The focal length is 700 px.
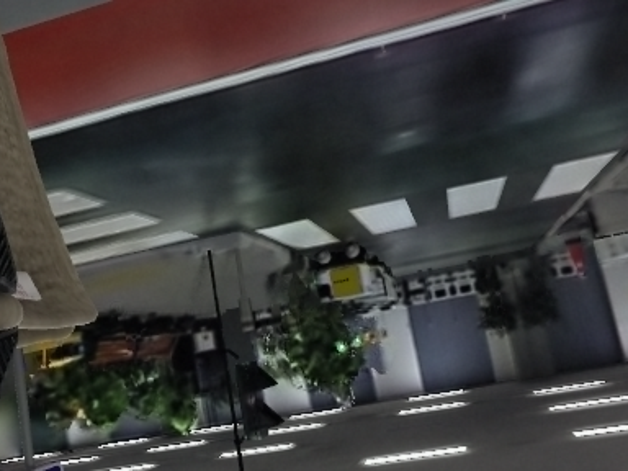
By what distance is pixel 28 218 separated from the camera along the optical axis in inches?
10.85

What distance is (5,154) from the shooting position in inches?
10.87

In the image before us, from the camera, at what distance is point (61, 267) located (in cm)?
27.8

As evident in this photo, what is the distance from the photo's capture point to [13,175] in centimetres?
27.7

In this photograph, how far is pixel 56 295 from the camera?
0.873 ft

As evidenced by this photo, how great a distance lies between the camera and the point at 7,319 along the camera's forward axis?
6.87 inches

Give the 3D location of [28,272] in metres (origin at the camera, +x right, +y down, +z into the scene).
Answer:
(-0.110, 0.014, 0.264)

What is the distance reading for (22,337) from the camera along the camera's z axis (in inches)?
9.86

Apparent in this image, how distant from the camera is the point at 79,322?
26.5 cm

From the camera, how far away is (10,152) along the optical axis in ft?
0.918
